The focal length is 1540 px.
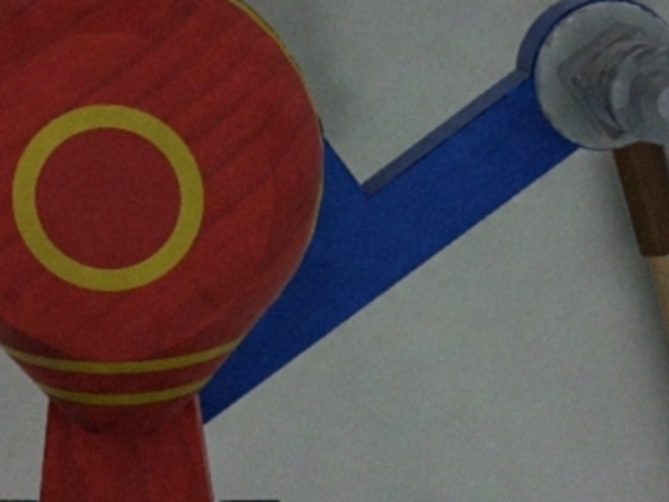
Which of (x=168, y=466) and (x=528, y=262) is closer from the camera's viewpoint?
(x=168, y=466)

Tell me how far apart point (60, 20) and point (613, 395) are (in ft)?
0.851

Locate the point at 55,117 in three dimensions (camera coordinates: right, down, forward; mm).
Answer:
(-25, -12, 135)

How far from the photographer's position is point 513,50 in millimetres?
350

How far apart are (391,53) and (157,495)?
206mm

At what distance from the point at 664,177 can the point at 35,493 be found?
6.37 inches

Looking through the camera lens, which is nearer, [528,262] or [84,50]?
[84,50]

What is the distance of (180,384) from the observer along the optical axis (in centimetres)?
14.8

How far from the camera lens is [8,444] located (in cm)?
35.5

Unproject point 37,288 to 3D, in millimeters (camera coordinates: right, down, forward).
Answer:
(-27, 3, 139)

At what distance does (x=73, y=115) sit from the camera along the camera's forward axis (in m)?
0.135

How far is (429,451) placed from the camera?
0.369m

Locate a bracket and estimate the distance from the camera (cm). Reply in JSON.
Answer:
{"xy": [373, 237], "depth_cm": 20.4}

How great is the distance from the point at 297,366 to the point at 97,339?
0.723 feet

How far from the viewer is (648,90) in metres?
0.180

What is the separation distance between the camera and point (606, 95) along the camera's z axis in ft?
0.615

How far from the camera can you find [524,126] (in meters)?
0.204
